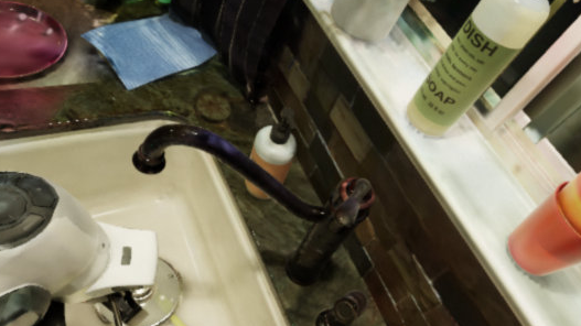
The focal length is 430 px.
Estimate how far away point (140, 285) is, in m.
0.47
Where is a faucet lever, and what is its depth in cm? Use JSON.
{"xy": [359, 199], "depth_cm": 42.3}
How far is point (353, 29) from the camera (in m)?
0.57
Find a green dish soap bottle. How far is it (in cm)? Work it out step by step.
Location: (486, 25)
Edges: (452, 41), (498, 74)
Span in pixels = sqrt((498 - 452)^2 + (74 - 41)^2) = 57 px
Real span ≈ 5.9 cm
Depth = focal length * real span / span in pixels = 430 * 5.9 / 57 = 44.5 cm
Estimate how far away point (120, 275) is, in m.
0.45
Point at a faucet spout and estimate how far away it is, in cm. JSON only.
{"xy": [155, 142], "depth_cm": 42.9}
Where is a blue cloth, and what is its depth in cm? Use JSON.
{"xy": [179, 46], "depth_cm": 84.1}
